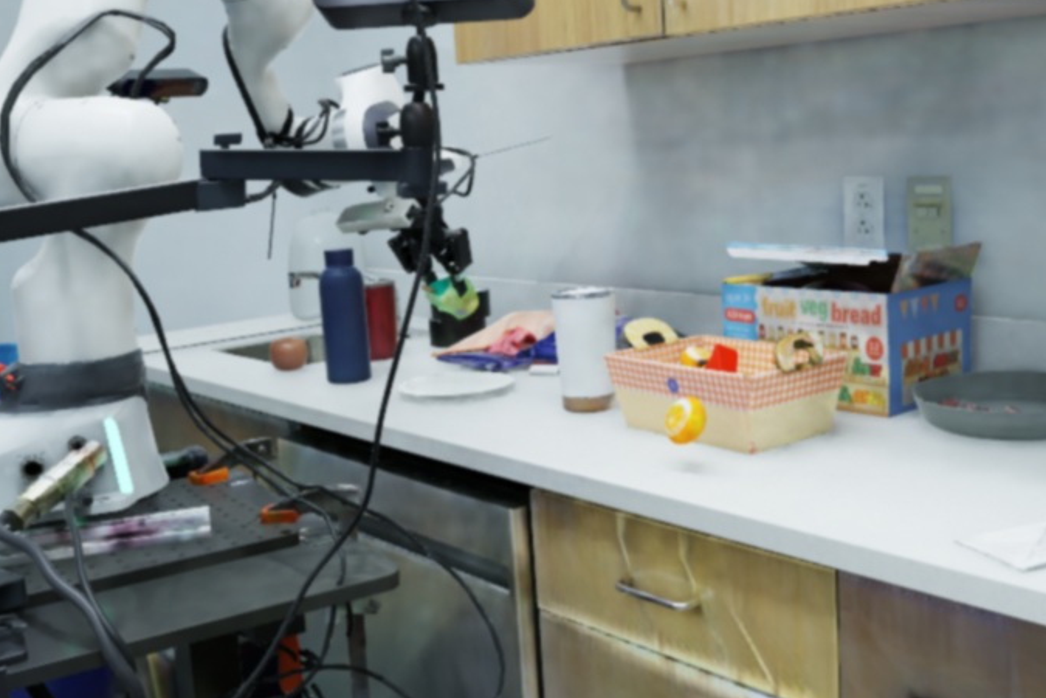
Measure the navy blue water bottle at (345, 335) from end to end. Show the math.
Physical span ≈ 18.5 cm
Opposite edges: (339, 268), (350, 383)
Apparent span = sqrt((350 - 339)^2 + (383 - 268)^2) = 116 px
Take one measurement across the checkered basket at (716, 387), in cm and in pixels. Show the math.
Physical span ≈ 28.6 cm
Opposite edges: (610, 379), (838, 397)
Apparent span = sqrt((838 - 610)^2 + (397 - 379)^2) = 229 px
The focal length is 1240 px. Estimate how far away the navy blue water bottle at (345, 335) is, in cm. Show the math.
Distance from the camera = focal length * physical span / apparent span = 1240 * 18.5 / 116 = 197.8 cm
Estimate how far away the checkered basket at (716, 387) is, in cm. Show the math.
Distance from the camera = focal length * physical span / apparent span = 1240 * 28.6 / 229 = 154.9 cm
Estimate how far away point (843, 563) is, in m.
1.13
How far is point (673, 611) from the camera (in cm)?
133.4
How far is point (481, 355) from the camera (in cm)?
210.2
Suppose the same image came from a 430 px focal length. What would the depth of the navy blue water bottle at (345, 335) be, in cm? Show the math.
Distance from the camera = focal length * physical span / apparent span = 430 * 18.5 / 116 = 68.6 cm
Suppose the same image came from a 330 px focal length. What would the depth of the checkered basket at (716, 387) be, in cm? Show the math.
Distance from the camera = focal length * physical span / apparent span = 330 * 28.6 / 229 = 41.2 cm
